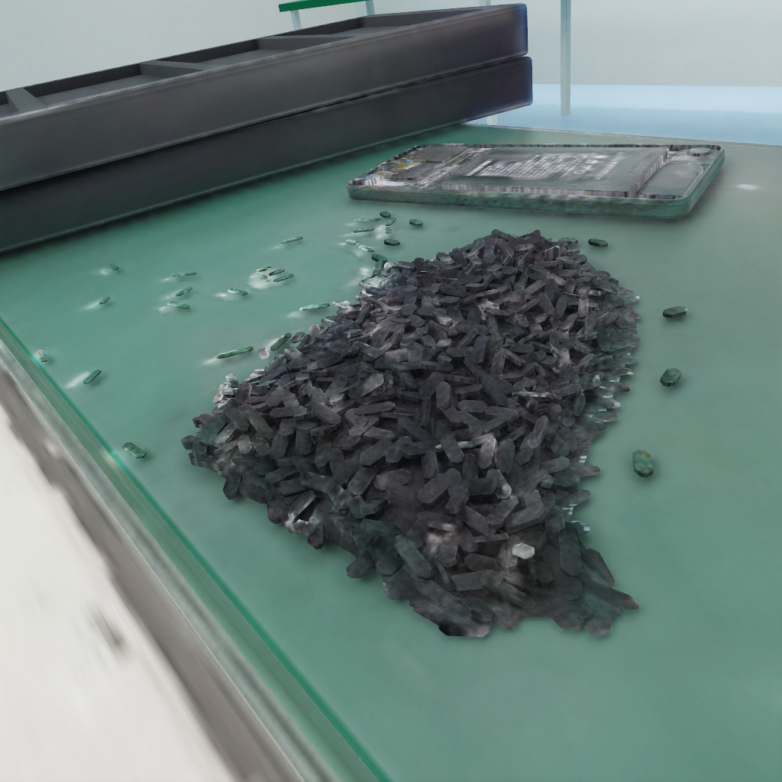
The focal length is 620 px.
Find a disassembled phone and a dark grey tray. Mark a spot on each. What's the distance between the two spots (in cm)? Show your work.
Disassembled phone: pixel (441, 176), depth ≈ 30.5 cm
Dark grey tray: pixel (194, 80), depth ≈ 33.4 cm
Difference in the image plane ≈ 14.4 cm
Depth difference = 33.4 − 30.5 = 2.9 cm
Straight-line distance = √(difference in the image plane² + depth difference²) = √(14.4² + 2.9²) = 14.7 cm
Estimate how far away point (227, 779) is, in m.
0.092
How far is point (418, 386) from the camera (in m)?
0.154
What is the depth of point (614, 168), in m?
0.272
